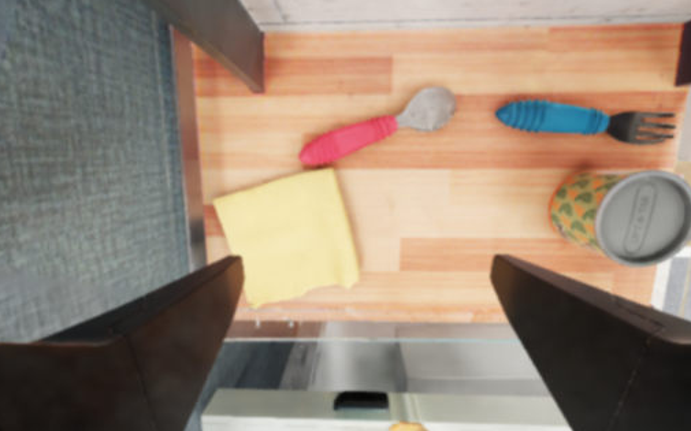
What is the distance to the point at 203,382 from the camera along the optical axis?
84 millimetres

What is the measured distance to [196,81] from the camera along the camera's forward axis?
262mm

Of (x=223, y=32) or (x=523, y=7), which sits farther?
(x=523, y=7)

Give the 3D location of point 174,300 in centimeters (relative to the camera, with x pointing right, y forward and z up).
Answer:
(-4.0, 7.2, -2.0)

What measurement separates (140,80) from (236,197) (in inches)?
4.44

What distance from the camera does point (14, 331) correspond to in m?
0.152

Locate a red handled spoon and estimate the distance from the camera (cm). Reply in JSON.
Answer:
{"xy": [423, 106], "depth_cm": 24.4}

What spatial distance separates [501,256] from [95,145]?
239mm

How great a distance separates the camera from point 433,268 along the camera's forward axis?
0.924 feet

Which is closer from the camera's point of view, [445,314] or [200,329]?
[200,329]

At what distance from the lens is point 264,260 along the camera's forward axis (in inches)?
10.83

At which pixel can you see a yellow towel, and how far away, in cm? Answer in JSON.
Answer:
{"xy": [296, 218], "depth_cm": 26.7}

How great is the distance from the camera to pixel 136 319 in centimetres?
6.4

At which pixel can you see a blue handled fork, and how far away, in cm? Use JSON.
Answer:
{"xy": [527, 112], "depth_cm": 24.2}

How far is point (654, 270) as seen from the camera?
274 mm

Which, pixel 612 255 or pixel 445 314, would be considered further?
pixel 445 314

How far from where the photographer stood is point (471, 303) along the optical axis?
286 millimetres

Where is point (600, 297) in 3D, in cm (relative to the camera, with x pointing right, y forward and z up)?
(5.9, 7.3, -1.9)

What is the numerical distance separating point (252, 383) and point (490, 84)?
0.521 meters

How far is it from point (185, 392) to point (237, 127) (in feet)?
0.757
